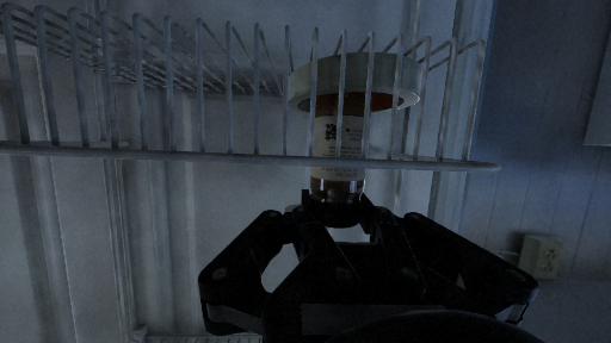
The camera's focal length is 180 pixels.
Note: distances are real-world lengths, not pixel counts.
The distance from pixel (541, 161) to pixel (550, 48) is 299 millimeters.
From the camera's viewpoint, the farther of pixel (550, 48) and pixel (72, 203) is pixel (550, 48).
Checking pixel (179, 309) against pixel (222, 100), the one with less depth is pixel (222, 100).
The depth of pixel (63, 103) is 187 millimeters.
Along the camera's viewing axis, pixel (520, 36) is 469 millimeters out.
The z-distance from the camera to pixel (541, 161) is 504 millimeters.
